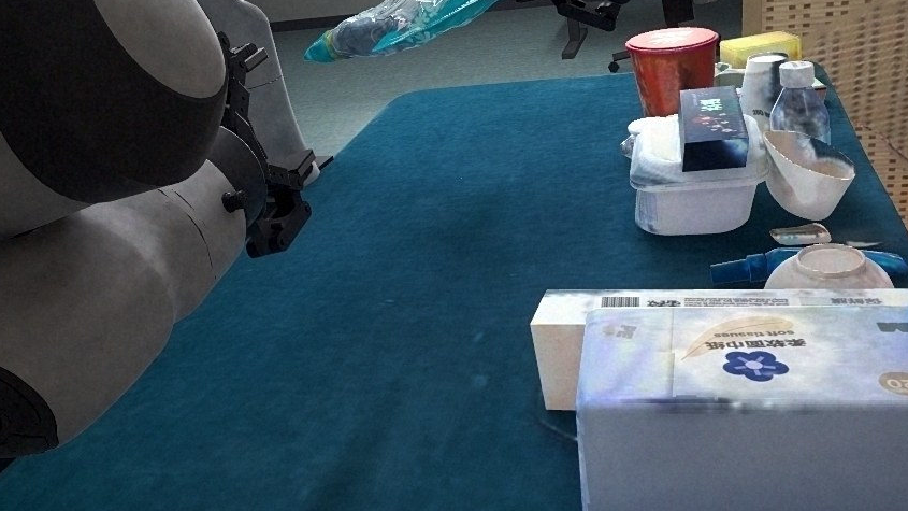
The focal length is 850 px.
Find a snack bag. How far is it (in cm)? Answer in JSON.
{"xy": [398, 26], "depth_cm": 79.9}
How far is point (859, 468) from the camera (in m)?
0.453
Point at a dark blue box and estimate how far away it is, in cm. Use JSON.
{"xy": [706, 117], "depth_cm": 84.7}
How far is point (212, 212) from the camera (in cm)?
44.2
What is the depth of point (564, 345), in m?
0.599
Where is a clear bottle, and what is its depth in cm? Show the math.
Location: (806, 113)
Edge pixels: (798, 88), (801, 147)
Size in pixels = sqrt((801 - 798)^2 + (147 - 88)^2) = 59 px
Actual size ≈ 6.0 cm
Depth = focal length * actual size / size in pixels = 850 * 6.0 / 59 = 86.4 cm
